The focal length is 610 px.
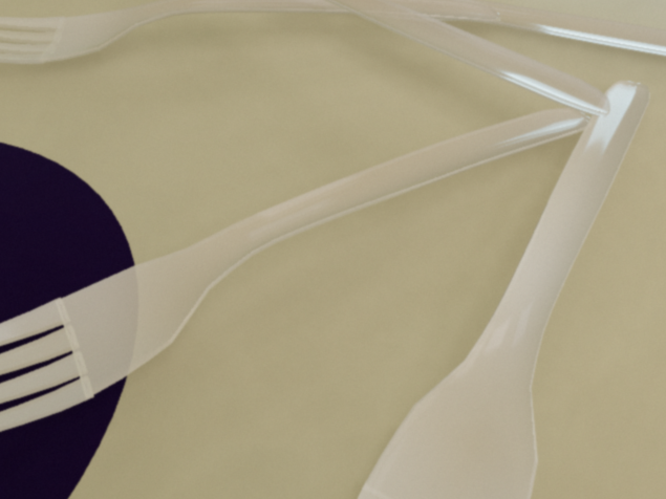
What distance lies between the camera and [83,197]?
0.136 m

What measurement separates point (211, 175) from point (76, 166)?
3.0cm

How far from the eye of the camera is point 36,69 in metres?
0.165

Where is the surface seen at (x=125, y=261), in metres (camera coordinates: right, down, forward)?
(-0.040, 0.002, 0.124)

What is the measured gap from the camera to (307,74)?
0.159 meters

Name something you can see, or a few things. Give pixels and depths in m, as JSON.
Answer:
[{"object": "white knife", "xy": [638, 33], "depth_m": 0.162}, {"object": "white fork", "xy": [147, 298], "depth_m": 0.115}]

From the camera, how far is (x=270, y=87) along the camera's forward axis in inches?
6.16

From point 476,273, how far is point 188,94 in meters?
0.087

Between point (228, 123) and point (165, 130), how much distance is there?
0.015 meters

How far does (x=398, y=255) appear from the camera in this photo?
0.121 m

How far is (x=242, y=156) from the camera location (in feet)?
0.463

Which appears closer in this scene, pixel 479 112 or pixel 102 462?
pixel 102 462

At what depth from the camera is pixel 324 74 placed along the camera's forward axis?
0.159 m

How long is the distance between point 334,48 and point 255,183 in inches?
2.11

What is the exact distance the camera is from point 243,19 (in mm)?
176

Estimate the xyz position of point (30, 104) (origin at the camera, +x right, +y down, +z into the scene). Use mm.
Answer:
(-73, -36, 156)

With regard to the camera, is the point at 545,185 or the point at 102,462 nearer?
the point at 102,462
